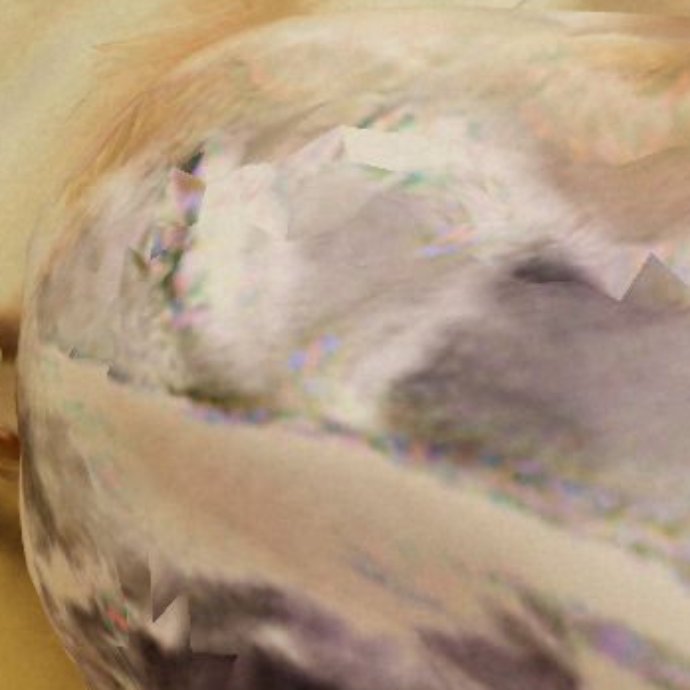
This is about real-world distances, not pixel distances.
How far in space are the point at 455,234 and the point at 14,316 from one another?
0.09 metres

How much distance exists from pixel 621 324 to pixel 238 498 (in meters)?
0.03

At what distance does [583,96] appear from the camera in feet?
0.58

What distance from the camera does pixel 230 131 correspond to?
7.19 inches

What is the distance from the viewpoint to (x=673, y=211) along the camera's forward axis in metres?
0.15

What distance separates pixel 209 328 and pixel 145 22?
0.12 meters

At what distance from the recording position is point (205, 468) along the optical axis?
0.16 m

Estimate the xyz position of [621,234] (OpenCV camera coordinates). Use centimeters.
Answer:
(2.0, -0.8, 15.4)

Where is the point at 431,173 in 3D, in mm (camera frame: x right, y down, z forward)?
(7, -14, 171)

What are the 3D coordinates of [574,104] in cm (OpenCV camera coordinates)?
(1.9, -2.0, 17.7)

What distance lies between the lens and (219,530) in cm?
16.4

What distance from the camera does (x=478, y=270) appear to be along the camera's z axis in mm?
152

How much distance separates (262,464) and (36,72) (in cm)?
12.9

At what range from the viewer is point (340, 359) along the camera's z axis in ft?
0.48

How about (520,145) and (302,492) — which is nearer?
(302,492)

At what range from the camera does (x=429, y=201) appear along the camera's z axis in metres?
0.17

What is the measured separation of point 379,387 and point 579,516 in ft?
0.06

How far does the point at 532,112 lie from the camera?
17.8cm
